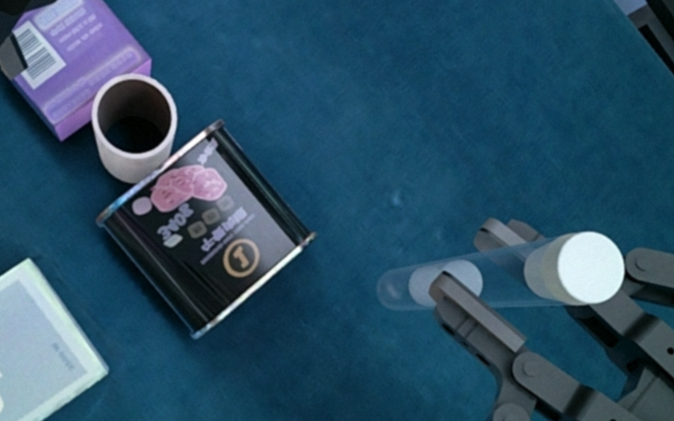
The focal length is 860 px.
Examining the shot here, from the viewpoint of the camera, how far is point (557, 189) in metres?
0.61

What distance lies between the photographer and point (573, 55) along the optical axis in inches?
24.60

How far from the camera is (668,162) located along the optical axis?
633mm

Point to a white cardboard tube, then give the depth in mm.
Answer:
[122, 164], 476 mm

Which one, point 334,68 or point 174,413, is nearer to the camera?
point 174,413

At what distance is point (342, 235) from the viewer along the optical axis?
573 mm

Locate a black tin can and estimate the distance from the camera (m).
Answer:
(181, 215), 0.501 m

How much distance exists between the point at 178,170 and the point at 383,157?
15.0cm

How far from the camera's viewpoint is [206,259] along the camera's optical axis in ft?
1.65

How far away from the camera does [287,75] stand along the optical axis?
1.887 feet

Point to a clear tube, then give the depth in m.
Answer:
(492, 275), 0.289 m

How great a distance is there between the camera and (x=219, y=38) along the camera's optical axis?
56.7 centimetres

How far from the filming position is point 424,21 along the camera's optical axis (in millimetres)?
602

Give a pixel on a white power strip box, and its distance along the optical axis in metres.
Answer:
[17, 359], 0.456 metres

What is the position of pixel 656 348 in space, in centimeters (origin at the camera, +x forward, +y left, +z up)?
(29.4, -10.6, -4.6)

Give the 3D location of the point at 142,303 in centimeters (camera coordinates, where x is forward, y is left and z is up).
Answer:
(53.8, 12.3, -5.9)

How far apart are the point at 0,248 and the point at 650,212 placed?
442 mm

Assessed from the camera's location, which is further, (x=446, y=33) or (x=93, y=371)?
(x=446, y=33)

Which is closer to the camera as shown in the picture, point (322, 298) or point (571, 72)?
point (322, 298)

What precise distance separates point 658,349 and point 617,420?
2.8 cm

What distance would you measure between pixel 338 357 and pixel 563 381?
0.920 ft
